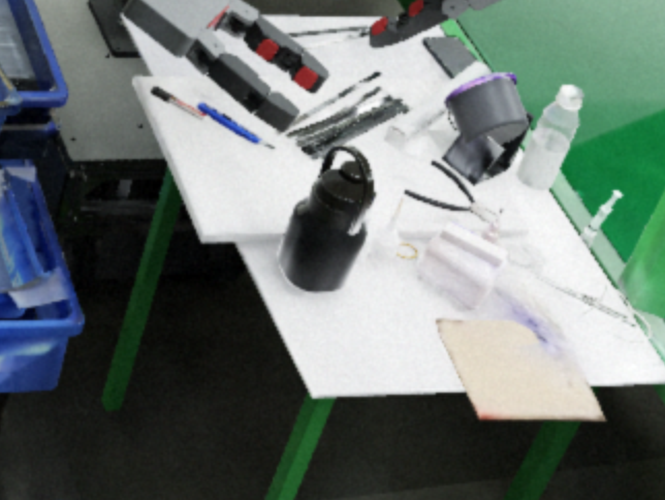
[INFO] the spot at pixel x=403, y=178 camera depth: 273 centimeters.
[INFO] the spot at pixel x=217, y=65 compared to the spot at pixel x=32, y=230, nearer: The spot at pixel x=217, y=65.
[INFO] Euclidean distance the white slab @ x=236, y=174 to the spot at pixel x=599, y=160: 70 centimeters.
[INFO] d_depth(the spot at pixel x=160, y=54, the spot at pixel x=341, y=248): 40 centimeters.
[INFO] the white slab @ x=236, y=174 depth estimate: 261 centimeters.
